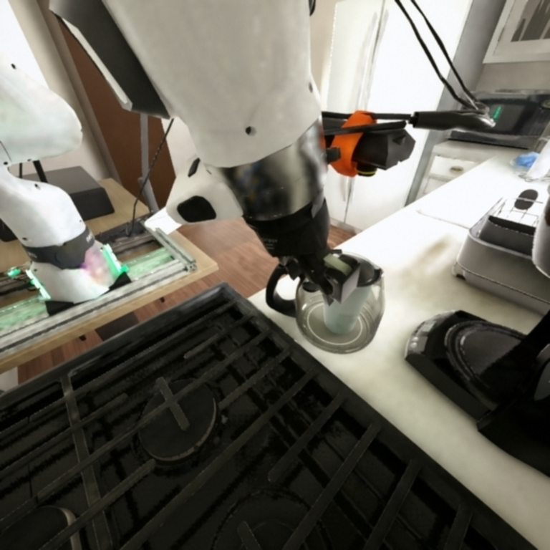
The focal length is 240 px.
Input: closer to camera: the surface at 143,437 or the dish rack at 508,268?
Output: The surface at 143,437
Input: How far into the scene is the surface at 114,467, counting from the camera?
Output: About 0.32 m
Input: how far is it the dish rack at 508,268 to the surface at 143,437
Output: About 0.69 m
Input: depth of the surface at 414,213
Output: About 0.87 m
